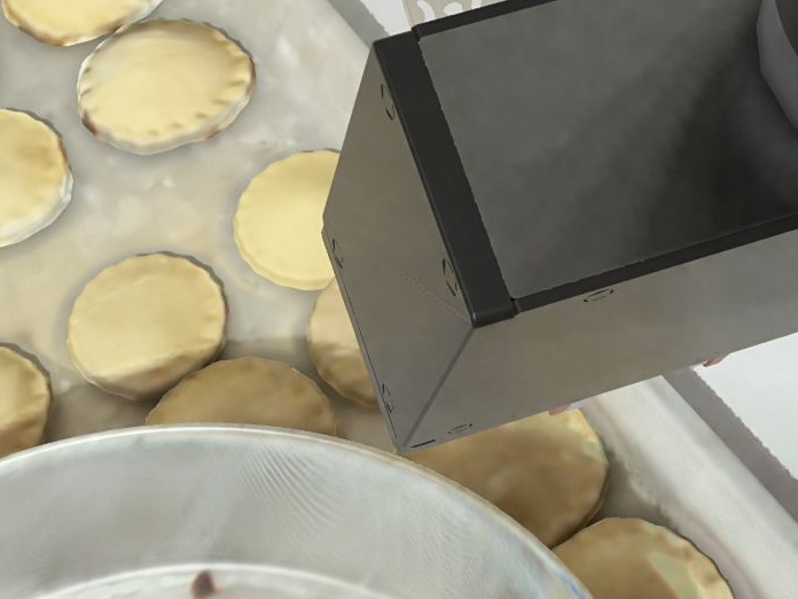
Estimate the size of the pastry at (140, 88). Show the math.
Real span ~ 5.7 cm
Endpoints: (77, 104), (253, 61)
Span in the image = sqrt((253 - 77)**2 + (104 - 61)**2) = 181 px
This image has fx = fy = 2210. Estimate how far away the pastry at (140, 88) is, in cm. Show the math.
Distance from the camera = focal length * real span / span in the image = 2210 * 5.7 / 181 = 69.6 cm
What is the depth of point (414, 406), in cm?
35.2
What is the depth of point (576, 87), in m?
0.309
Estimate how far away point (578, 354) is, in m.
0.343
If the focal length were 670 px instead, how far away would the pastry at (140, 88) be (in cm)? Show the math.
Distance from the camera = focal length * real span / span in the image = 670 * 5.7 / 181 = 21.1 cm
